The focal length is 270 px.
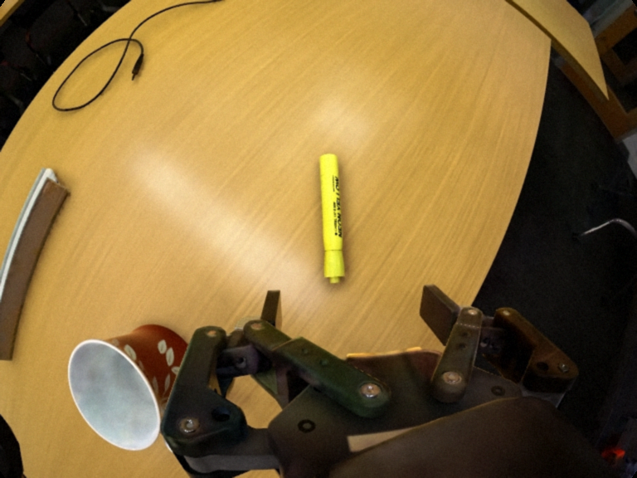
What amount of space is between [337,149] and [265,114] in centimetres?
8.9

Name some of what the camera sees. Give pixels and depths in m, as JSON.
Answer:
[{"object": "yellow marker", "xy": [333, 233], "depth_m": 0.238}, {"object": "black cable", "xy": [135, 67], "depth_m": 0.259}, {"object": "angled bar", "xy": [24, 262], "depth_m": 0.200}]

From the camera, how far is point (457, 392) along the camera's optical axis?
0.203ft

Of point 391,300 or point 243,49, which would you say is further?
point 243,49

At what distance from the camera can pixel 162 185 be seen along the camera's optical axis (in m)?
0.250

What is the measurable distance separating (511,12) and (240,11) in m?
0.621

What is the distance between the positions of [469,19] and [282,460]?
0.621 m

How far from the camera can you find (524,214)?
1103mm

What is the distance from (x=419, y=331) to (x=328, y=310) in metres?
0.095

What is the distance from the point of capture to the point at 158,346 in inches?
7.43

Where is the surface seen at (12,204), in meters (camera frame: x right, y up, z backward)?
(-0.479, 0.054, -0.226)

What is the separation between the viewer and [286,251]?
0.821 feet

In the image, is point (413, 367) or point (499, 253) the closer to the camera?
point (413, 367)

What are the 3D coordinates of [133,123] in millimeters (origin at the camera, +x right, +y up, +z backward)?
(-226, 142, -258)

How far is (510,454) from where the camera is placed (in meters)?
0.023

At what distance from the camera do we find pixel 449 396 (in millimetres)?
63

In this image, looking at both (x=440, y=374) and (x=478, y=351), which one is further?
(x=478, y=351)

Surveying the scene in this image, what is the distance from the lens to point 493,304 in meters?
1.021
